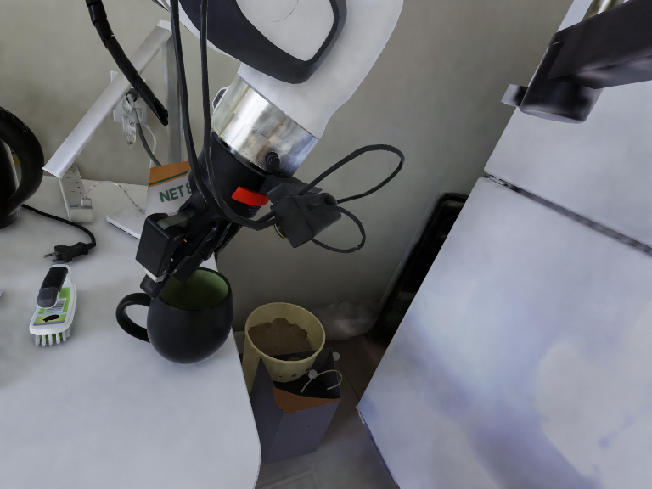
Question: How much distance separates the camera from the surface at (x=108, y=192) in centimetres? Number only.
Answer: 74.1

Question: How much distance separates the camera from the surface at (x=535, y=19) in centimetres? Number only.
Answer: 105.9

Question: How much distance separates the camera from the black mug at (x=185, y=317) in centimetres? Number only.
Answer: 35.3

Question: How much distance separates the camera from the black power cord at (x=64, y=255) in centimetres? Number only.
Answer: 50.1

Question: How much distance separates the camera from the surface at (x=378, y=484) in centimetres? Number only.
Answer: 105.3

